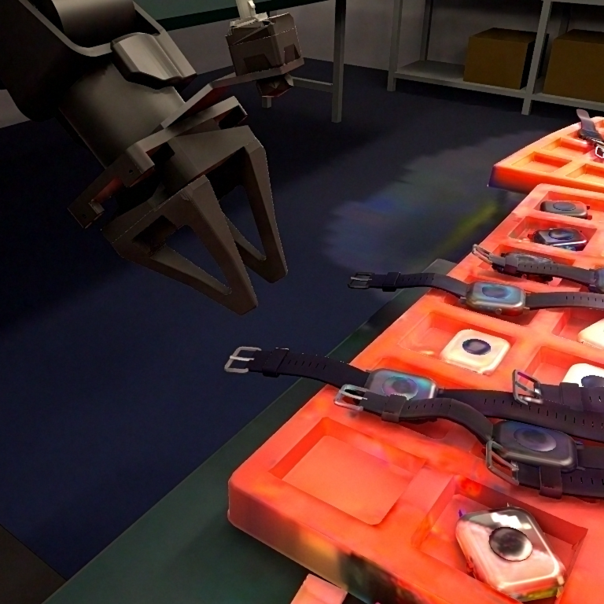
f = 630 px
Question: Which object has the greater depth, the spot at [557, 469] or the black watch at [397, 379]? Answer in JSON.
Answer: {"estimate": "black watch at [397, 379]"}

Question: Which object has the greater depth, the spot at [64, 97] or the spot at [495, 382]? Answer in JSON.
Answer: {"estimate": "spot at [495, 382]"}

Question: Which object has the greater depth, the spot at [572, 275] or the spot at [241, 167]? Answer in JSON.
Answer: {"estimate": "spot at [572, 275]"}

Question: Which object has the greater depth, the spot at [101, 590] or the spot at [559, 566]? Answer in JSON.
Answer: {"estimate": "spot at [101, 590]"}

